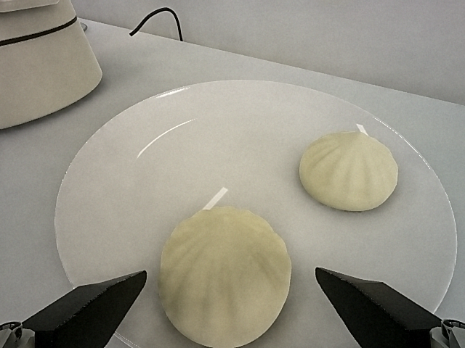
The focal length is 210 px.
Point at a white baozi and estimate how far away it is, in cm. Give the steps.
Location: (345, 163)
Endpoints: (344, 210), (352, 131)
Size in pixels = √((352 − 344)² + (210 − 131)²) = 79 px
True size ≈ 6.4 cm
Depth = focal length × true size ÷ size in pixels = 210 × 6.4 ÷ 79 = 17.0 cm
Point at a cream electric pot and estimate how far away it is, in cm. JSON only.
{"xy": [28, 77], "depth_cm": 25.6}
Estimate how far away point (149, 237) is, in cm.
16.0
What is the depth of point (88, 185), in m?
0.177
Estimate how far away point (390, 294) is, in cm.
7.0
